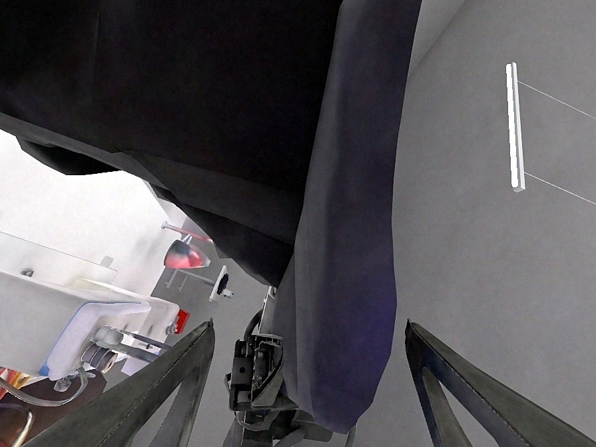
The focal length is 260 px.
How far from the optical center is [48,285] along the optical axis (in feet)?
1.095

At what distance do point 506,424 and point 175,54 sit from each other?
0.172m

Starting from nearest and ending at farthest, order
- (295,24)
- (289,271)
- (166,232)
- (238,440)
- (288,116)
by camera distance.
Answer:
(295,24) < (288,116) < (289,271) < (238,440) < (166,232)

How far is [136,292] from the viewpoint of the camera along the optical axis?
0.994 meters

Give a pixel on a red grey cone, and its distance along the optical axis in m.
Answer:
(188, 257), 0.842 m

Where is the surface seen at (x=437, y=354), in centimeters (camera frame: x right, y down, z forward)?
(5.2, 4.8, 9.8)

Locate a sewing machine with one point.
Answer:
(26,330)

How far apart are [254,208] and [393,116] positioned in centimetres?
14.4

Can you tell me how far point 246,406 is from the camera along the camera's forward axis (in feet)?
0.881

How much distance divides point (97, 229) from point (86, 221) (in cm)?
5.2

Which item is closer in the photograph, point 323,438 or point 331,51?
point 331,51

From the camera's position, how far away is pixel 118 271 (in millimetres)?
796

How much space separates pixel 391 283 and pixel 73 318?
15.04 inches

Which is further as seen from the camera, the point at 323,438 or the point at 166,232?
the point at 166,232

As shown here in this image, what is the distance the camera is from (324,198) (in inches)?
4.00

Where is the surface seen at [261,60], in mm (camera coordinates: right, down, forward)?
(-16, -71, 108)

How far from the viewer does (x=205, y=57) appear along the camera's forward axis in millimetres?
111

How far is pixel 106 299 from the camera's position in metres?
0.384

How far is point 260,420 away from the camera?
350mm
